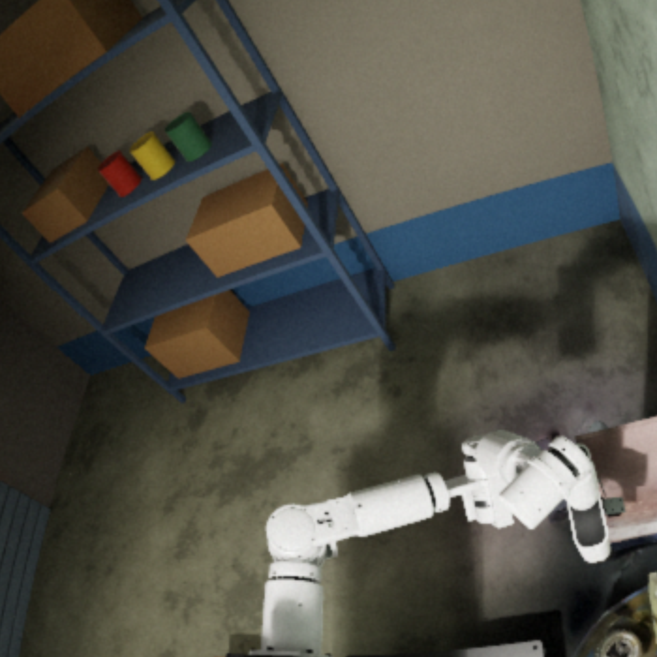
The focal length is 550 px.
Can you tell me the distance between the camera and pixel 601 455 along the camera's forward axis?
2.704ft

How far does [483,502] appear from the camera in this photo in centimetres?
83.3

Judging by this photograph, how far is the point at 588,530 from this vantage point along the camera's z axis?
65.2 cm

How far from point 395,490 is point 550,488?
0.301 m

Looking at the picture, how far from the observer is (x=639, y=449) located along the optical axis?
80.7cm

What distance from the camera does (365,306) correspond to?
2205mm

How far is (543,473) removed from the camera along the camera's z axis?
57.5 centimetres

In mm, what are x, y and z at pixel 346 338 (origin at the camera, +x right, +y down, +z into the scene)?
(78, 45, 2393)

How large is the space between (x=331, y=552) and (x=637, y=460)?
0.569m

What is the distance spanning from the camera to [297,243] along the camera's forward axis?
206.3 centimetres

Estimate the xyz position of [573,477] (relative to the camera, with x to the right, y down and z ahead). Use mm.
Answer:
(278, 172, 570)

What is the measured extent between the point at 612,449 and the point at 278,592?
1.922 ft

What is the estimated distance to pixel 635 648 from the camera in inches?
34.26

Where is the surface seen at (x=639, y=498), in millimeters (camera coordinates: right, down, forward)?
(636, 355, 971)

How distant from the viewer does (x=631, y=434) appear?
30.28 inches

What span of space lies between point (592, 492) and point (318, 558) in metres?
0.443
